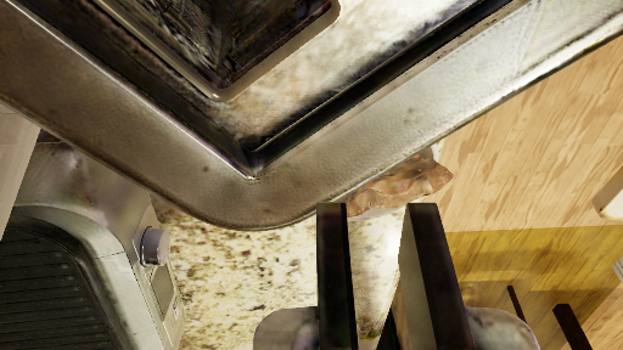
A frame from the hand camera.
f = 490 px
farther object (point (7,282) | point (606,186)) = point (606,186)
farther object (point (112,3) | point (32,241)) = point (32,241)
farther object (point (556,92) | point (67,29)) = point (556,92)
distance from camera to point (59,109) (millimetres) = 123
